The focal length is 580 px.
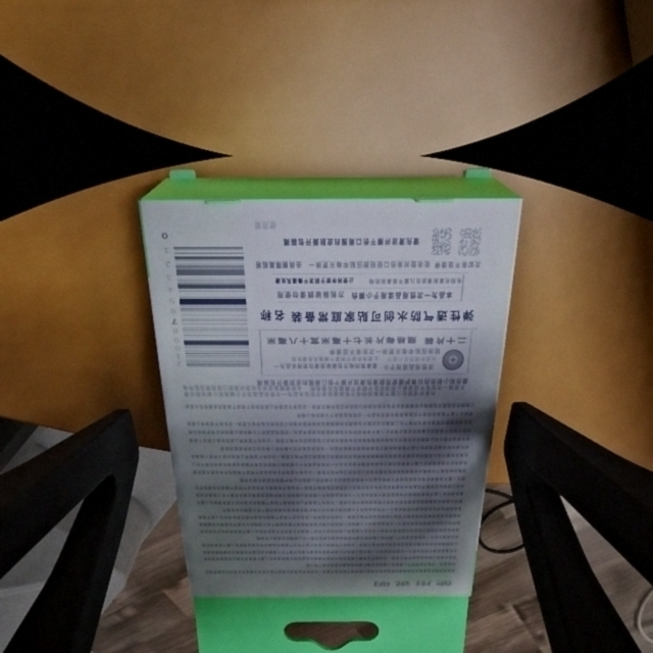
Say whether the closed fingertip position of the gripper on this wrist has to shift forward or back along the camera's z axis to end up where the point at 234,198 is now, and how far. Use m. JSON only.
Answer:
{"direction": "back", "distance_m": 0.023}

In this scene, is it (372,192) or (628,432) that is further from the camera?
(628,432)

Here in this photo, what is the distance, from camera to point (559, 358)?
0.472 feet

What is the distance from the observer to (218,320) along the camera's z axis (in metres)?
0.117

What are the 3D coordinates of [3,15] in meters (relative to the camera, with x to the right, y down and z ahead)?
(-0.063, -0.061, 0.114)

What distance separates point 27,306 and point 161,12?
7.3cm

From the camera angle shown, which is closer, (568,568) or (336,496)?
(568,568)

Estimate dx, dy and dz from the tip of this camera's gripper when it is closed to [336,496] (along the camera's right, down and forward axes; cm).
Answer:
(0.4, 1.6, 0.3)

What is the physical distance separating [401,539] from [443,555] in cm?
1.2

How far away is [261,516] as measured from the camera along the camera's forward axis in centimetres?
13.7

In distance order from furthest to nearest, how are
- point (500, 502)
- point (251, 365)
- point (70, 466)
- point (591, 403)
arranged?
1. point (500, 502)
2. point (591, 403)
3. point (251, 365)
4. point (70, 466)

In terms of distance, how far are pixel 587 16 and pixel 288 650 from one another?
16.4cm

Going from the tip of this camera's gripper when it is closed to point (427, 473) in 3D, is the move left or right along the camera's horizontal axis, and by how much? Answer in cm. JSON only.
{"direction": "right", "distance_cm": 2.4}

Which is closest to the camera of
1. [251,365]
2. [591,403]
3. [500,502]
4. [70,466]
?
[70,466]

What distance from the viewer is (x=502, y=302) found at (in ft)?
0.382

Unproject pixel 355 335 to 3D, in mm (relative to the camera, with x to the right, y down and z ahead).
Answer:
(6, 2, 119)

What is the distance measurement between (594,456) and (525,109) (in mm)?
71

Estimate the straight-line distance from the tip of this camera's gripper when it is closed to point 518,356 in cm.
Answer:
5.3

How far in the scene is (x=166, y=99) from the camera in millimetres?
120

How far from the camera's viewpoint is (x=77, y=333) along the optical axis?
0.140 meters

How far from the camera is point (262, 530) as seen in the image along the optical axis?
0.456 feet

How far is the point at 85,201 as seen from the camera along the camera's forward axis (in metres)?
0.128

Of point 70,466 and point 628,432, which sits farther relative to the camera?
point 628,432

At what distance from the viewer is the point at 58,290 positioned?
13.6 centimetres

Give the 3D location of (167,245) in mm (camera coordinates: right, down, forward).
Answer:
(-30, -16, 111)

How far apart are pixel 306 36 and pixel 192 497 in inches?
4.05
